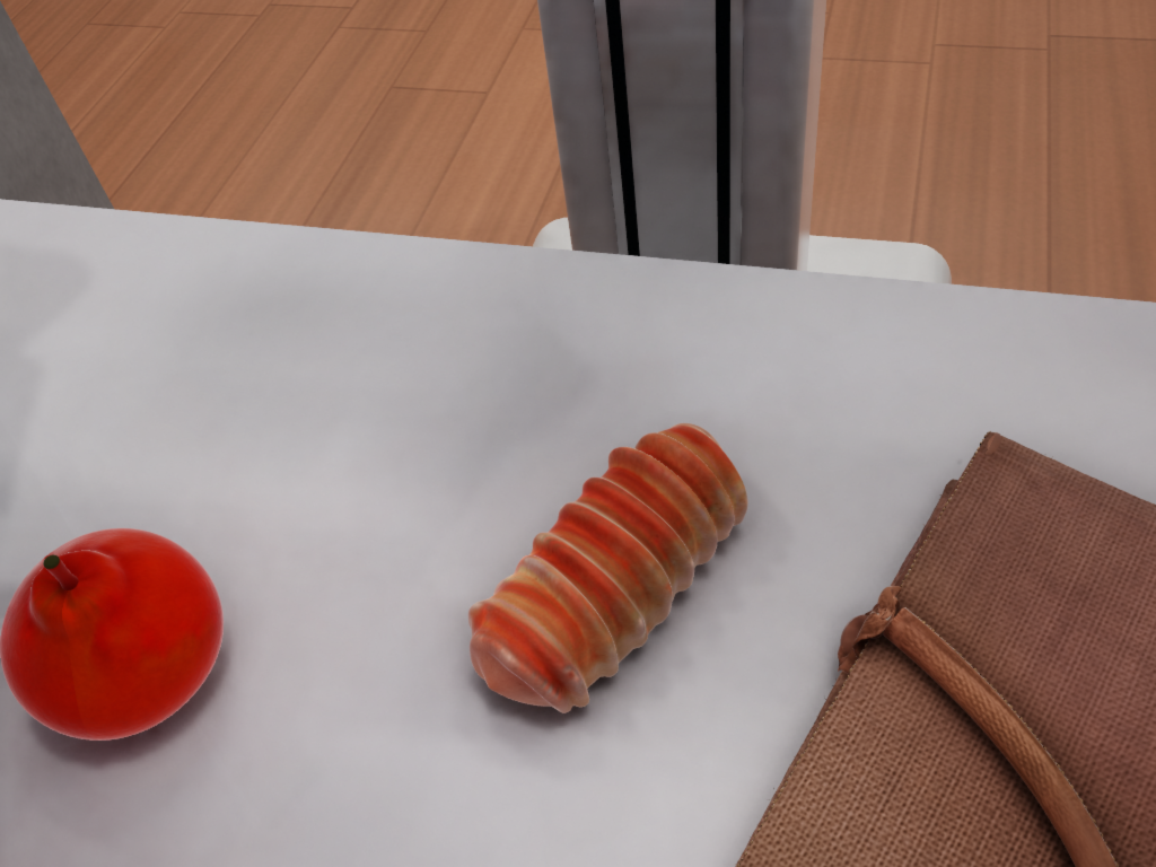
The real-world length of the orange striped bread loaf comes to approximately 6in.
